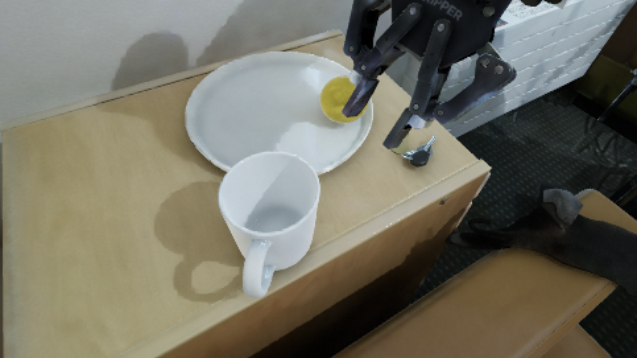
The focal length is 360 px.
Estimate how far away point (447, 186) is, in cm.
45.4
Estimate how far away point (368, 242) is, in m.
0.414
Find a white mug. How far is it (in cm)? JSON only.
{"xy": [278, 214], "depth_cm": 41.0}
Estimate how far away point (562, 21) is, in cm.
114.3
